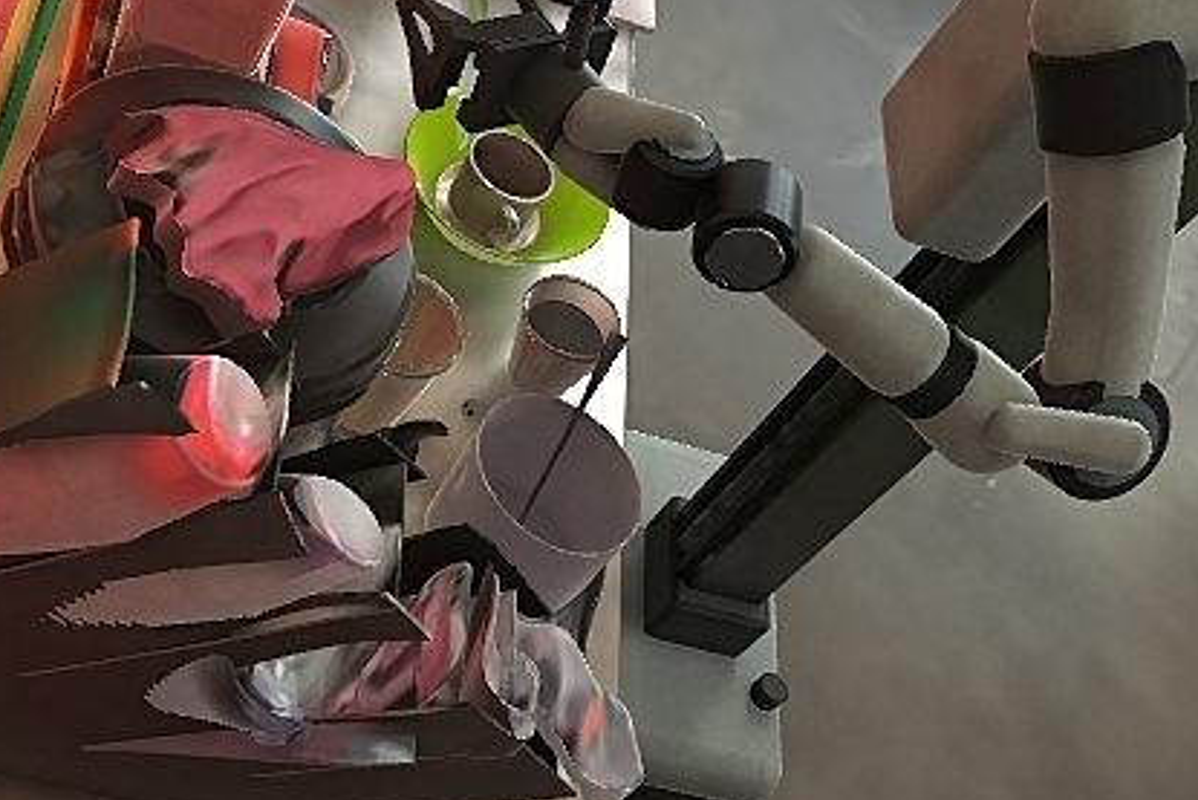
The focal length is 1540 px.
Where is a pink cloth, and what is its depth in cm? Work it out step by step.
Position in the image: (217, 186)
Edges: (218, 107), (326, 288)
Apparent span = sqrt((326 - 218)^2 + (288 - 107)^2) = 211 px
True span: about 10.9 cm
Distance from the camera = focal length * true span / apparent span = 1540 * 10.9 / 211 = 79.6 cm
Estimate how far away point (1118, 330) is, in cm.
97.0
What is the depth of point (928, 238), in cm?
123.5
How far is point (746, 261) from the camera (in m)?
0.917
